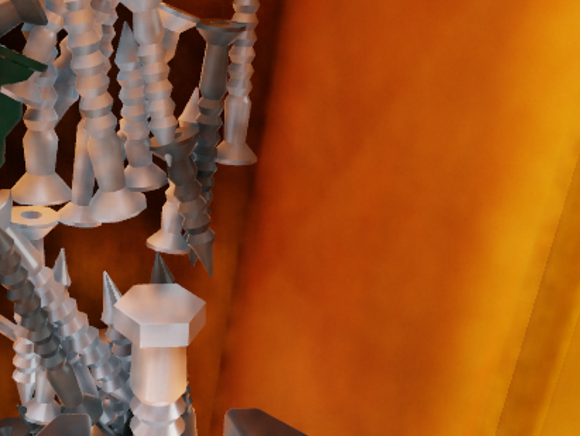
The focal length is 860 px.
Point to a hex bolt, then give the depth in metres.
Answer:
(160, 359), 0.111 metres

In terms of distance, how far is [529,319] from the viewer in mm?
90

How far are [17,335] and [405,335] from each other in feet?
0.172

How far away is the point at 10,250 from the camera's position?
0.345ft

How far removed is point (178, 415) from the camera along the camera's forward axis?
11.6 cm

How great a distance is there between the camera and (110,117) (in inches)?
4.25

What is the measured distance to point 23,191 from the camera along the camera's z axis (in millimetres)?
106

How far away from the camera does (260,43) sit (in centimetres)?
12.3

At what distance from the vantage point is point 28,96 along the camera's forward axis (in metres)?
0.100

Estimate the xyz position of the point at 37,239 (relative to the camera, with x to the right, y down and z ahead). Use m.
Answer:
(-0.034, 0.003, 0.111)

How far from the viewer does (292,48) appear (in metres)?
0.121

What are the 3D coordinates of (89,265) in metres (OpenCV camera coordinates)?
(-0.029, 0.007, 0.121)
